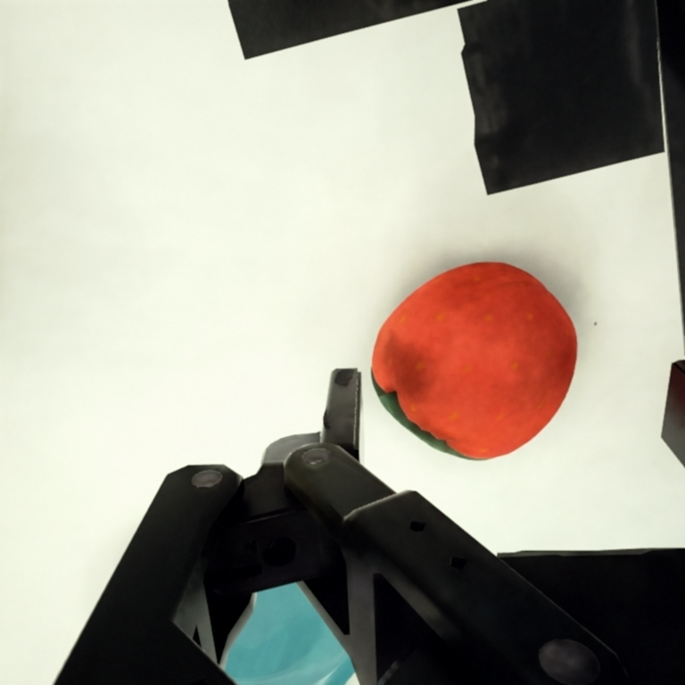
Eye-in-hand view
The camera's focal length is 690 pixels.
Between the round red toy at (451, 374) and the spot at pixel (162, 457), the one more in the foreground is the round red toy at (451, 374).
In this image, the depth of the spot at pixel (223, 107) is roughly 19.1 centimetres.
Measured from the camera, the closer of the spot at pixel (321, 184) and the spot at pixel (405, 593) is the spot at pixel (405, 593).
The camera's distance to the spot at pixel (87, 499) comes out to 24.0 centimetres.
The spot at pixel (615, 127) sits 19.1 centimetres from the camera.
